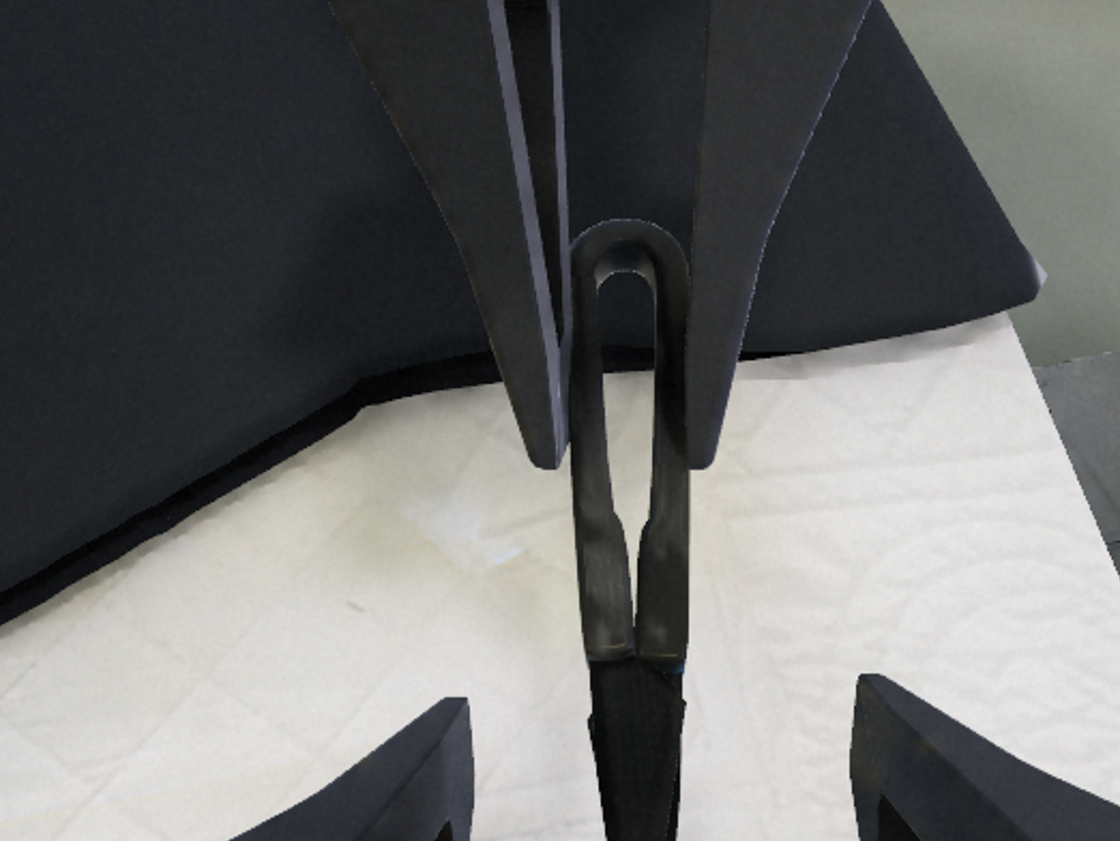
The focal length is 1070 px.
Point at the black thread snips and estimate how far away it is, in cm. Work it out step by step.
Pixel: (636, 833)
Opposite edges: (579, 613), (688, 611)
Span in the image = √((688 - 579)² + (613 - 611)²) = 109 px
Actual span ≈ 1.3 cm
Distance from the camera = focal length · actual span / span in the image = 1070 · 1.3 / 109 = 12.8 cm
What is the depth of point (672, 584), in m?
0.13
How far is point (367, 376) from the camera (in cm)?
24.9
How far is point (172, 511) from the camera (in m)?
0.24
